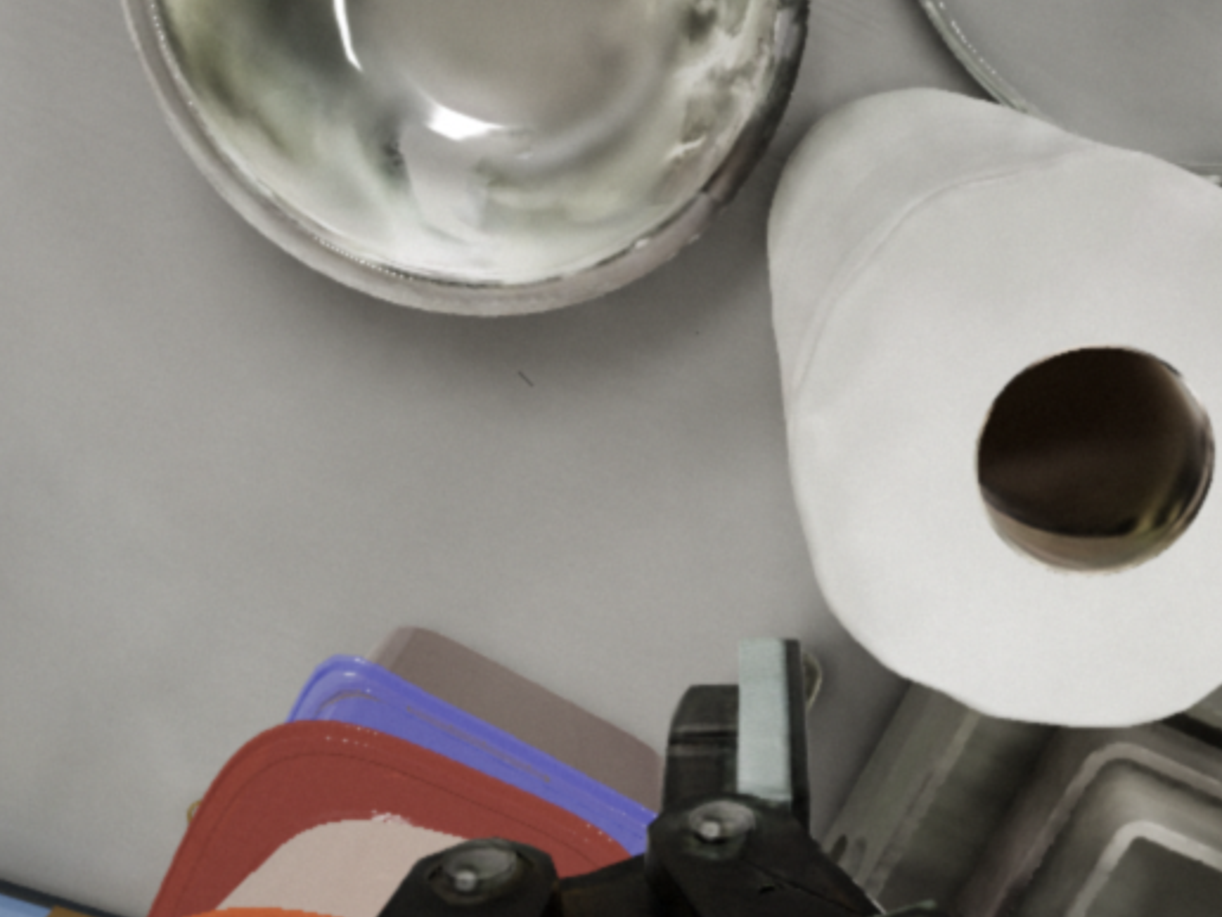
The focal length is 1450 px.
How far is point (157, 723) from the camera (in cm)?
57.1
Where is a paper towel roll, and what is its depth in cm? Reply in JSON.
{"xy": [1173, 415], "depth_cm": 27.8}
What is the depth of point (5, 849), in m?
0.587
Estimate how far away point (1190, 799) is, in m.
0.499
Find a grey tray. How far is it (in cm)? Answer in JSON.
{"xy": [1097, 745], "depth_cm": 49.3}
